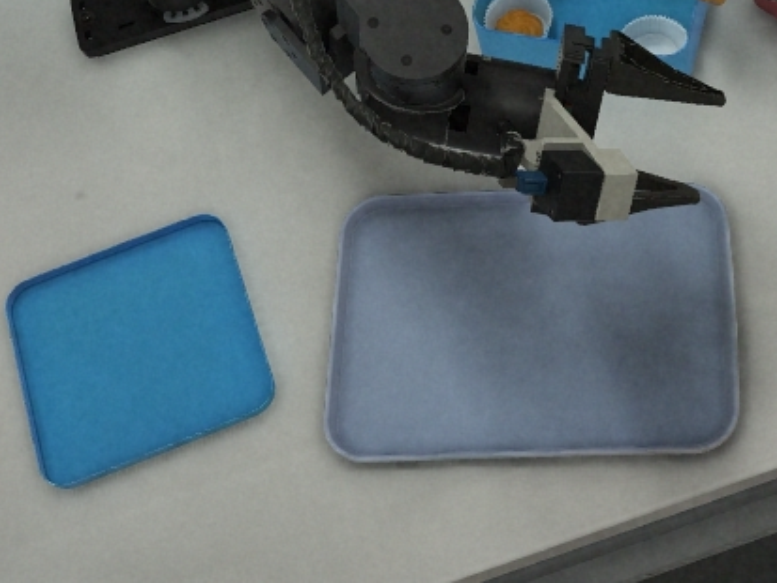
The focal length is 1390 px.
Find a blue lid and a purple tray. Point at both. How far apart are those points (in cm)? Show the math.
Blue lid: at (143, 392), depth ≈ 108.3 cm
Purple tray: at (604, 362), depth ≈ 106.1 cm
Difference across the image ≈ 35.8 cm
Depth difference = 108.3 − 106.1 = 2.2 cm
Distance = √(difference across the image² + depth difference²) = √(35.8² + 2.2²) = 35.9 cm
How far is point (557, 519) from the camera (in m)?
1.010
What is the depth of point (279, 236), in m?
1.139
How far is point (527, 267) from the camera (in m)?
1.104
